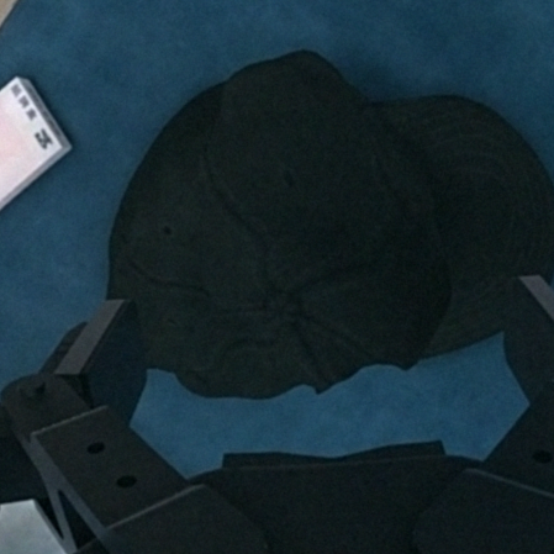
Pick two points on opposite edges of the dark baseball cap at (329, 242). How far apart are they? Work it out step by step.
Real span ≈ 13.1 cm
Edge pixels: (280, 56), (363, 367)
Apparent span = √((363 − 280)² + (367 − 56)²) = 322 px
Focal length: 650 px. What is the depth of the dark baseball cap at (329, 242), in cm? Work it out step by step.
Distance = focal length × real span / apparent span = 650 × 13.1 / 322 = 26.4 cm
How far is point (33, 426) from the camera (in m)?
0.090
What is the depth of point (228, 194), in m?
0.244
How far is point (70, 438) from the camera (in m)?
0.079
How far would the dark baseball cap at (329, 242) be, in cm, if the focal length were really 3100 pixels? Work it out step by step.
Distance = focal length × real span / apparent span = 3100 × 13.1 / 322 = 126.1 cm
